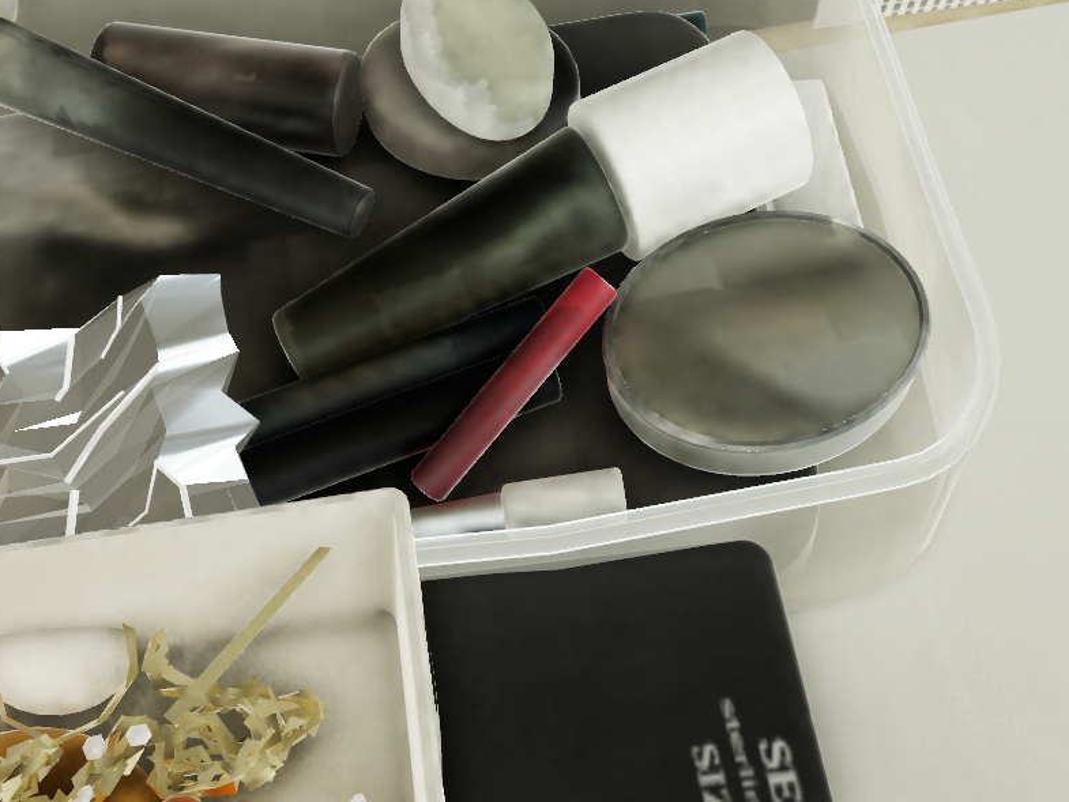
<question>Please work out how wide the round compact is. Give it in inches.</question>
<answer>2.3</answer>
<question>What is the depth value of the round compact (inches)?</question>
<answer>11.5</answer>
